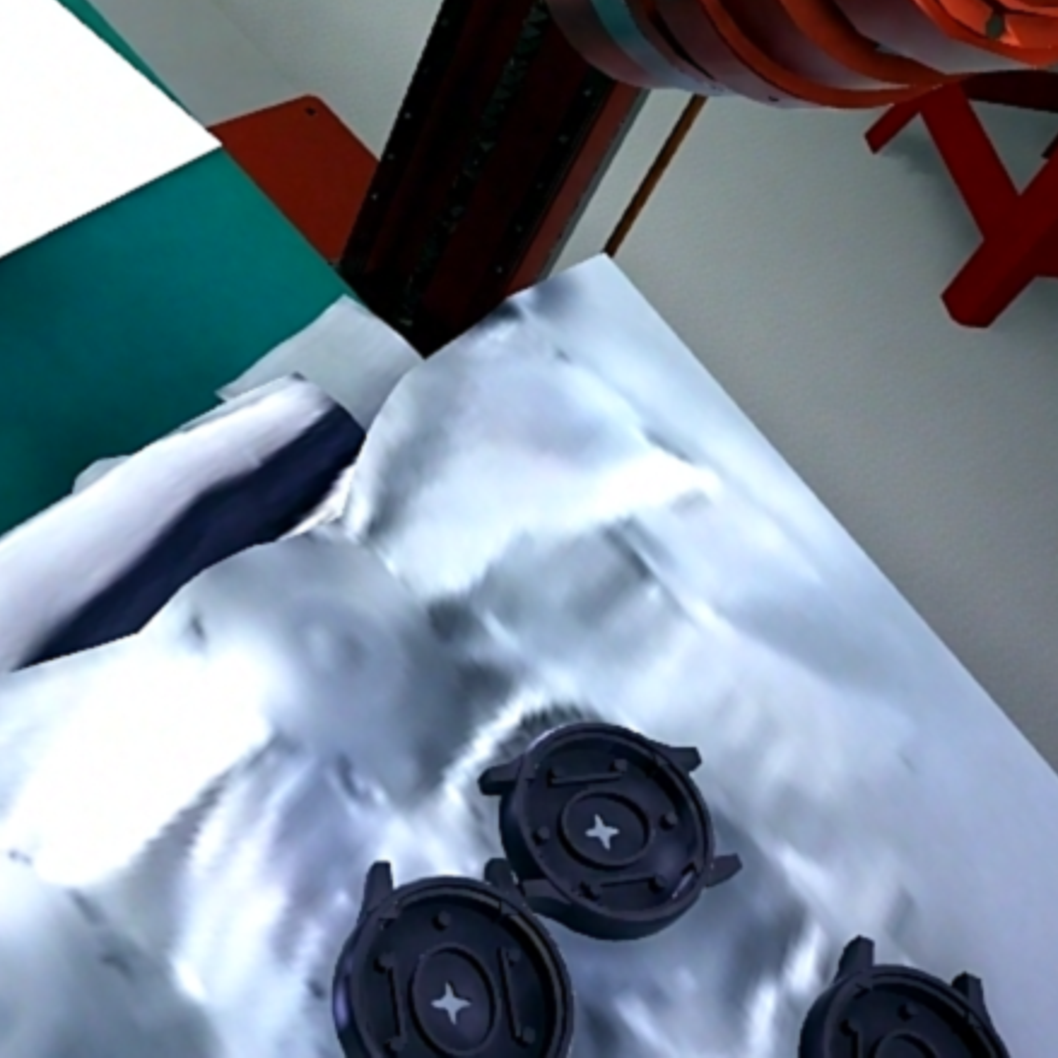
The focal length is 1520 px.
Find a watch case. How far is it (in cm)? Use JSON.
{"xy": [391, 938], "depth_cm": 30.9}
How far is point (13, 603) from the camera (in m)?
0.348
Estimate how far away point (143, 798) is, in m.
0.316
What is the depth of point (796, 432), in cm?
171.2
